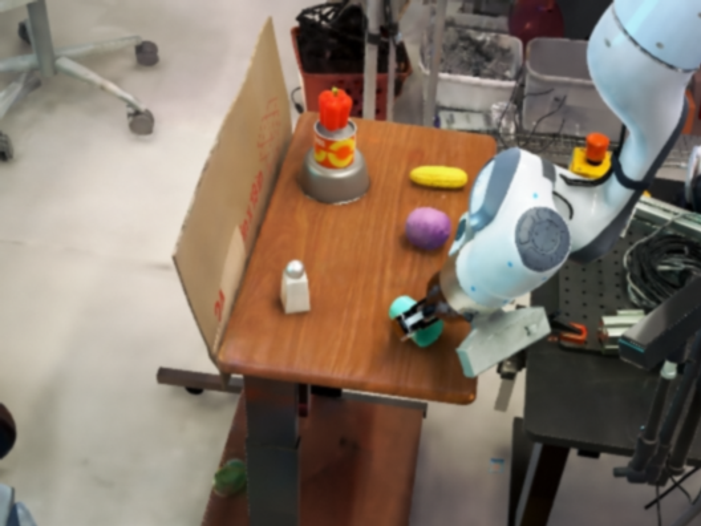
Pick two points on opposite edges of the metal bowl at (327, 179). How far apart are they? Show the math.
Actual size: about 11.3 cm
Edges: (299, 174), (370, 178)
Apparent size = sqrt((370 - 299)^2 + (178 - 174)^2) = 71 px
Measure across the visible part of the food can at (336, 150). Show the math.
Actual size: about 6.1 cm
Edges: (314, 149), (354, 152)
Apparent size = sqrt((354 - 314)^2 + (152 - 149)^2) = 40 px
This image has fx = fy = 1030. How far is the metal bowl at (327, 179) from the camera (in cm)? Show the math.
Distance from the camera = focal length * actual size / apparent size = 1030 * 11.3 / 71 = 163.9 cm
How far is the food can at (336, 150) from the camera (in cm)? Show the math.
Distance from the camera = focal length * actual size / apparent size = 1030 * 6.1 / 40 = 157.1 cm
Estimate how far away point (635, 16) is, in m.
1.002
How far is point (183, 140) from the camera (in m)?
2.961
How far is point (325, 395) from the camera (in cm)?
221.8
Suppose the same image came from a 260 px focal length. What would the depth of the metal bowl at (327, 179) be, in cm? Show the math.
Distance from the camera = focal length * actual size / apparent size = 260 * 11.3 / 71 = 41.4 cm
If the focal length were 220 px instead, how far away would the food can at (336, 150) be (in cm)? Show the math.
Distance from the camera = focal length * actual size / apparent size = 220 * 6.1 / 40 = 33.5 cm
